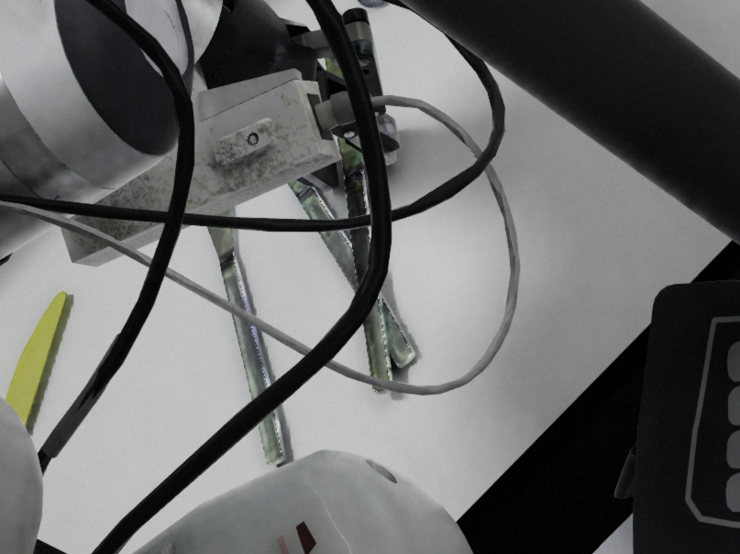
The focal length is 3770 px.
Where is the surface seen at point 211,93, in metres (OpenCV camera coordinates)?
(-0.069, -0.079, 1.632)

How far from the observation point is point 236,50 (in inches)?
65.54

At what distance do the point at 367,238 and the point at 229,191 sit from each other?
0.600ft

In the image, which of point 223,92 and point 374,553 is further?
point 223,92

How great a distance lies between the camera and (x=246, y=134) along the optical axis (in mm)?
1608

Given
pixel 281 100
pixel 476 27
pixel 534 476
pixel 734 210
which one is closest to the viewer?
pixel 476 27

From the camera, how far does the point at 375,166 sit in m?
1.204

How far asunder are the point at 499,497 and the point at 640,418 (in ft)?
0.540

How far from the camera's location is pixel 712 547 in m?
1.532

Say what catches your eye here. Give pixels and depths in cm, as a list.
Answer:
- silver knife [399, 343]: 176.1 cm
- yellow knife [23, 388]: 187.7 cm

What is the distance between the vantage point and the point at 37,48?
1.497 meters

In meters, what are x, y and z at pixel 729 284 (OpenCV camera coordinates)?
(0.149, 0.003, 1.568)

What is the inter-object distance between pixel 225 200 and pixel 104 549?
43.8 centimetres

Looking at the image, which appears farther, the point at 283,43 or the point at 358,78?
the point at 283,43

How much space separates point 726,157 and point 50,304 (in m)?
0.975

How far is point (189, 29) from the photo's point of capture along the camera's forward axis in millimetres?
1550

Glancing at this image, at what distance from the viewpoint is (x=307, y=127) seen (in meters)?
1.599

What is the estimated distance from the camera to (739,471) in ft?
5.041
